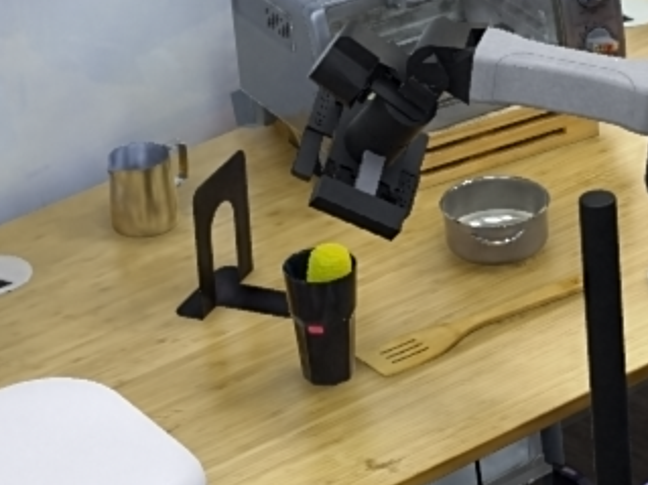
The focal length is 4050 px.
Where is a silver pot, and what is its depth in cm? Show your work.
Position in the image: (506, 222)
Edge pixels: (442, 220), (547, 220)
Span in pixels = 547 − 442 = 105 px
Physical span ≈ 11.4 cm
Depth = focal length × physical span / span in pixels = 4050 × 11.4 / 105 = 439.7 cm
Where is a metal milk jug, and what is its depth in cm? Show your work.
Position in the image: (139, 195)
Edge pixels: (146, 142), (151, 237)
Span in pixels = √((151 − 146)² + (237 − 142)²) = 95 px
Physical span ≈ 11.1 cm
Depth = focal length × physical span / span in pixels = 4050 × 11.1 / 95 = 473.2 cm
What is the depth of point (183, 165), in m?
4.54
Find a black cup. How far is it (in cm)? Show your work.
Position in the image: (321, 323)
Edge pixels: (292, 316), (355, 316)
Span in pixels = 355 − 292 = 63 px
Physical span ≈ 6.4 cm
Depth = focal length × physical span / span in pixels = 4050 × 6.4 / 63 = 411.4 cm
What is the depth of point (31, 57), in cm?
454.7
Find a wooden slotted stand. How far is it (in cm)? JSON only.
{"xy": [486, 159], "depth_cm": 458.0}
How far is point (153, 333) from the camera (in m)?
4.30
